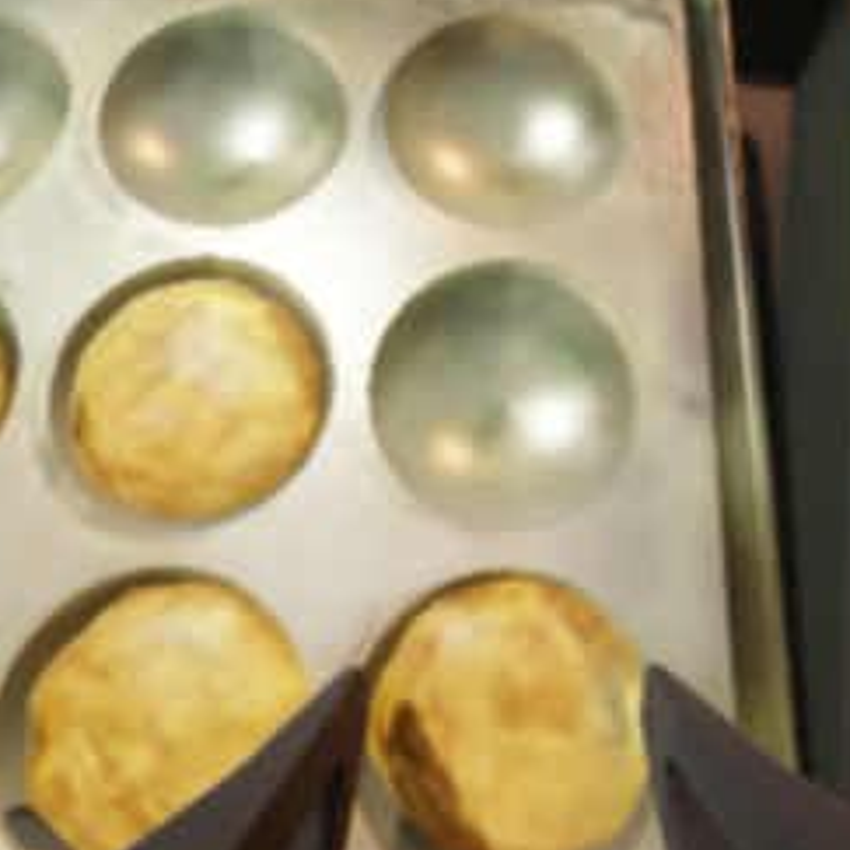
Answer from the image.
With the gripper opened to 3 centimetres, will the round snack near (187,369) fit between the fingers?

No

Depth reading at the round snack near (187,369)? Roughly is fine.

I'd say 12 centimetres.

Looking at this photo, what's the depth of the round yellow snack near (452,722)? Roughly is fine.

I'd estimate 11 centimetres.

